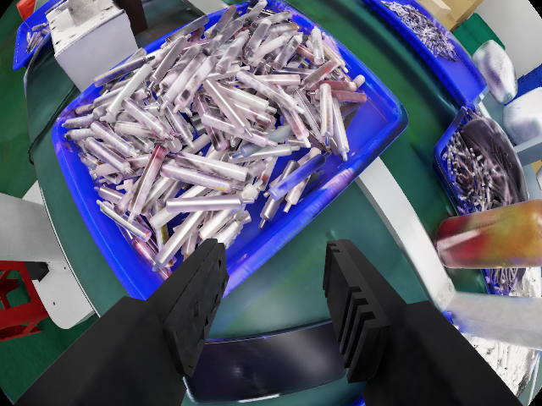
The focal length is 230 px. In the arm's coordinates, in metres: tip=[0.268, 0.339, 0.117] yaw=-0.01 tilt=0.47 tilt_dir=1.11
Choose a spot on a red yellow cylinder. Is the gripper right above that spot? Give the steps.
Red yellow cylinder: pixel (506, 234)
Spot straight below the gripper: (247, 252)
Offset right in the picture ≈ 0.238 m
Offset up in the picture ≈ 0.004 m
Picture right, in the arm's axes = (cos(yaw), sin(yaw)) = (cos(-0.01), sin(-0.01)) = (1.000, -0.010)
Picture up, in the arm's axes = (-sin(yaw), cos(yaw)) = (0.010, 1.000)
Move = offset right · picture right + offset up · picture up = 0.238 · (1.000, -0.010) + 0.004 · (0.010, 1.000) = (0.238, 0.002) m
Target = tip + move = (0.268, 0.339) + (0.238, 0.002) = (0.506, 0.341) m
Length of the move = √(0.238² + 0.002²) = 0.238 m
Lined up (within 0.02 m)? 0.238 ≥ 0.02, so no
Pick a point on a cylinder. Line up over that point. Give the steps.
Cylinder: pixel (235, 115)
Spot straight below the gripper: (247, 252)
Offset right in the picture ≈ -0.016 m
Offset up in the picture ≈ 0.099 m
Picture right, in the arm's axes = (cos(yaw), sin(yaw)) = (cos(-0.01), sin(-0.01)) = (1.000, -0.010)
Picture up, in the arm's axes = (-sin(yaw), cos(yaw)) = (0.010, 1.000)
Move = offset right · picture right + offset up · picture up = -0.016 · (1.000, -0.010) + 0.099 · (0.010, 1.000) = (-0.015, 0.099) m
Target = tip + move = (0.268, 0.339) + (-0.015, 0.099) = (0.253, 0.438) m
Length of the move = √((-0.015)² + 0.099²) = 0.100 m
Lined up before the move (within 0.02 m)? 0.100 ≥ 0.02, so no
